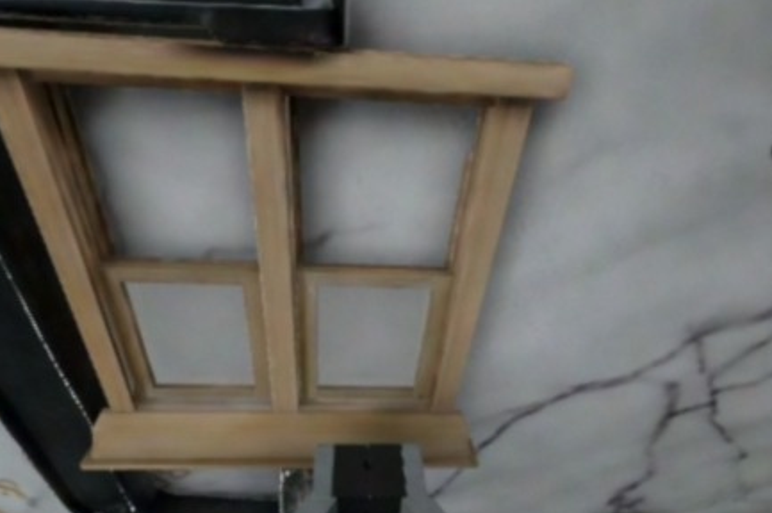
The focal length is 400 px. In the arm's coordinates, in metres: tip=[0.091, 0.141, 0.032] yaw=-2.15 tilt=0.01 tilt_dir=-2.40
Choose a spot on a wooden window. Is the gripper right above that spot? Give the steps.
Wooden window: pixel (334, 337)
Where the gripper would land: (363, 355)
Offset right in the picture ≈ -0.010 m
Offset up in the picture ≈ 0.009 m
Picture right, in the arm's axes = (cos(yaw), sin(yaw)) = (cos(-2.15), sin(-2.15)) = (-0.547, -0.837)
Picture up, in the arm's axes = (-sin(yaw), cos(yaw)) = (0.837, -0.547)
Move = offset right * picture right + offset up * picture up = -0.010 * (-0.547, -0.837) + 0.009 * (0.837, -0.547) = (0.013, 0.003) m
New position = tip + move = (0.091, 0.141) + (0.013, 0.003) = (0.104, 0.144) m
Distance to move = sqrt(0.013^2 + 0.003^2) = 0.013 m
Lined up (within 0.02 m)? 0.013 < 0.02, so yes
